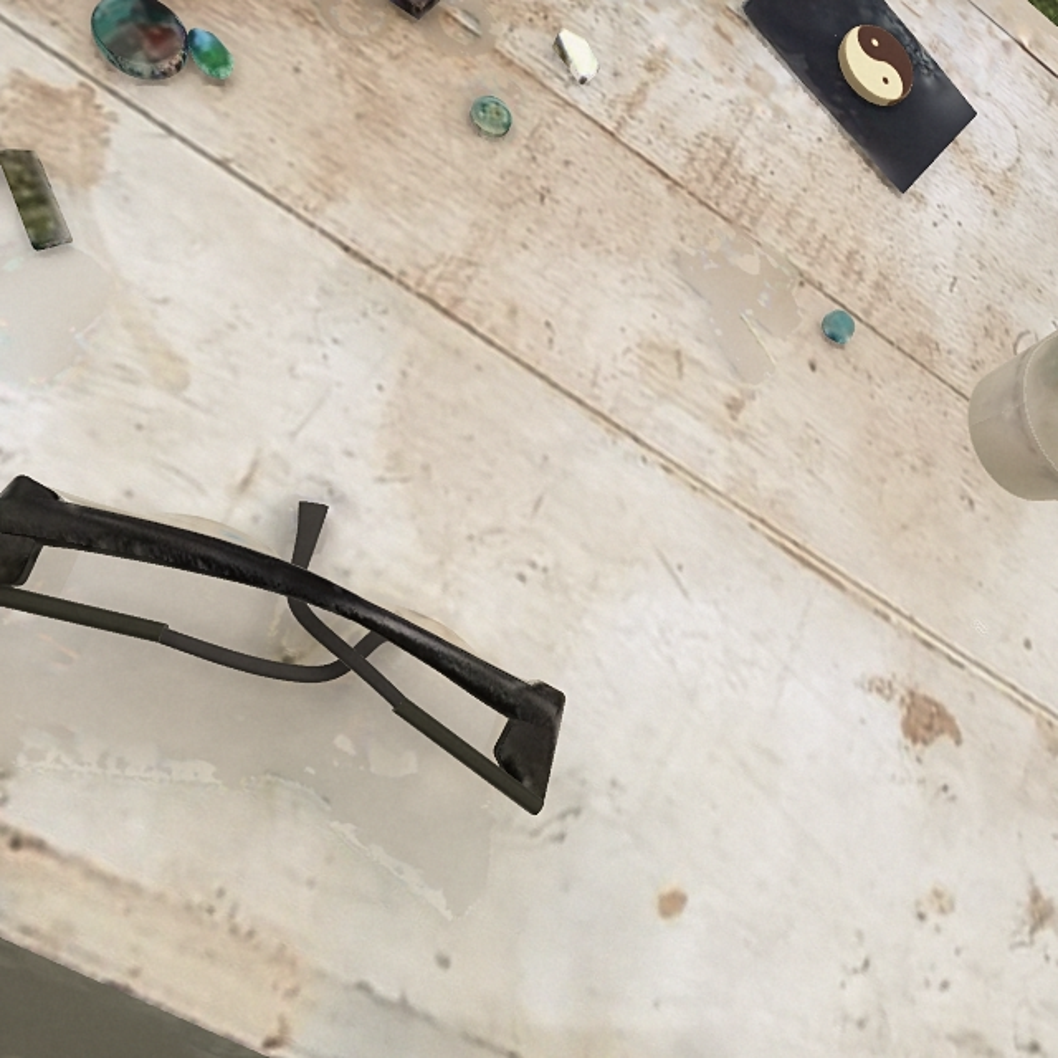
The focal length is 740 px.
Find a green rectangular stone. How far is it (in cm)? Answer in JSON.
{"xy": [27, 166], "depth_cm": 23.1}
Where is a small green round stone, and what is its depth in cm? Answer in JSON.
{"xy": [490, 118], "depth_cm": 28.3}
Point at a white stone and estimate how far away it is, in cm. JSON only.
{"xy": [566, 43], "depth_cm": 30.0}
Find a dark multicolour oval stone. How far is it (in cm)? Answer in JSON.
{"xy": [141, 53], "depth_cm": 24.6}
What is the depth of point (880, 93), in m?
0.344
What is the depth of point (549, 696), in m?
0.199
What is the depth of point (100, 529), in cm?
17.1
